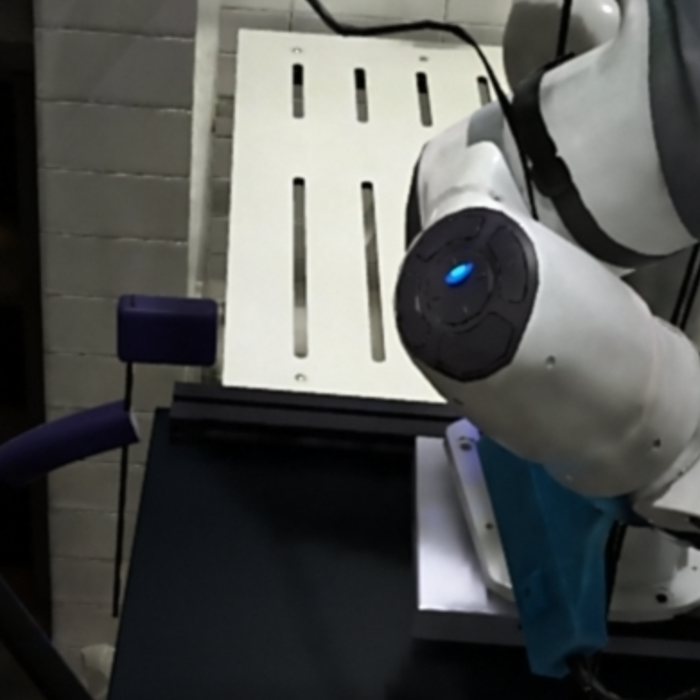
Question: Now find how far the surface at column 397, row 374 is from the surface at column 261, row 374. In cm, please.
Answer: 15.5cm

Question: is the surface at column 397, row 374 closer than 300cm to the camera
Answer: Yes

Question: Check whether the surface at column 444, row 388 lies at a greater depth than the surface at column 261, row 374.
Answer: No

Question: Which sits in front relative to the camera, the surface at column 636, row 598 or the surface at column 338, row 180?
Answer: The surface at column 636, row 598

